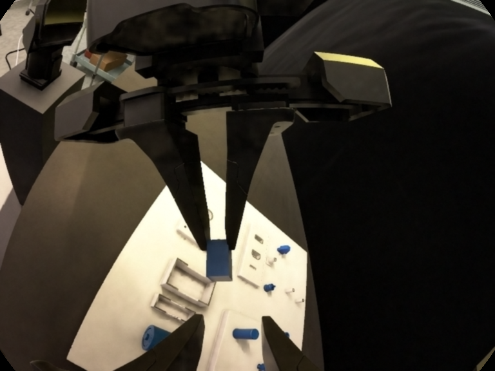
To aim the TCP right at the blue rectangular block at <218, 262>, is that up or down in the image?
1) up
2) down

1

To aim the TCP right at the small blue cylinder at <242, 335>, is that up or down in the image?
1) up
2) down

2

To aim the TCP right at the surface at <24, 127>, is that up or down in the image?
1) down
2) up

2

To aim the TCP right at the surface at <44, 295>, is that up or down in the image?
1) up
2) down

2

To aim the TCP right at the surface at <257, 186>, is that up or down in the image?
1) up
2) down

1

